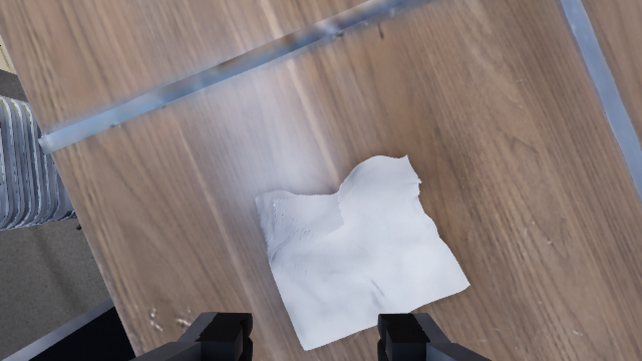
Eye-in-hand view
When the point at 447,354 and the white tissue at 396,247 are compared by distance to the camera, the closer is the point at 447,354.
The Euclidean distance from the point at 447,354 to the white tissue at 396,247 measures 0.18 meters.
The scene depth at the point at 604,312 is 0.24 meters.
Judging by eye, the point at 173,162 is 0.23 meters from the camera.
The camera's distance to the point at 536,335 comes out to 0.24 meters.
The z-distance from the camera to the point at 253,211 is 0.23 meters.
